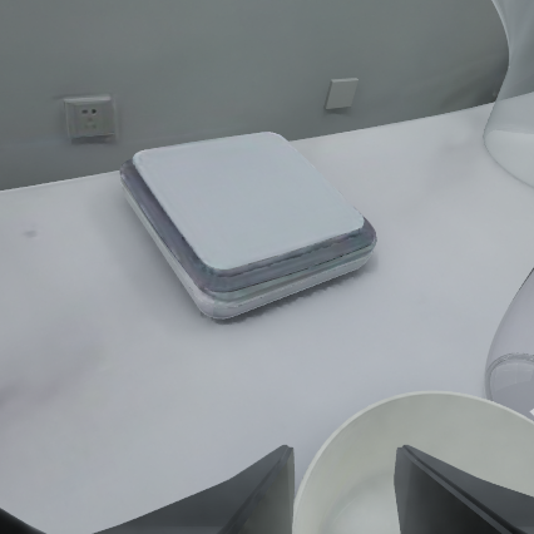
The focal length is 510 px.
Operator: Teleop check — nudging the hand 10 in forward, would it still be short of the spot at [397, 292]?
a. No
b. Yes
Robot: a
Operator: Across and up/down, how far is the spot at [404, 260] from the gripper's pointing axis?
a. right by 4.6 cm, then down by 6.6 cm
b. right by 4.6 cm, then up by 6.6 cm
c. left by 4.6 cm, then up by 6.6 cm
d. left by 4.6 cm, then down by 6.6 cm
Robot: a
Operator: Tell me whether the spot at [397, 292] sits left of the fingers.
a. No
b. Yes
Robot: a
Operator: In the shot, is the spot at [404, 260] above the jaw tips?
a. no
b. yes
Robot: b
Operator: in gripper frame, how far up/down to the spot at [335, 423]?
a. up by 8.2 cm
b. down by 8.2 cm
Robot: b
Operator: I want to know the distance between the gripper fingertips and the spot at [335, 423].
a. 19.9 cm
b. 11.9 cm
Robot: b
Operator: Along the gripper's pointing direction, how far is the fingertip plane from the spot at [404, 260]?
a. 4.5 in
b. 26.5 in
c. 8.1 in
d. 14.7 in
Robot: c
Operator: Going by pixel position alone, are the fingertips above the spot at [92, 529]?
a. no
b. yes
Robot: b
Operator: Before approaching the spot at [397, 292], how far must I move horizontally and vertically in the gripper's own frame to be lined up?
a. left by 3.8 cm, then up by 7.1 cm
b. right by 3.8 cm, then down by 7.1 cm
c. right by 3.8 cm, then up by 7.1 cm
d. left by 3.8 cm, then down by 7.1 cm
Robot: b
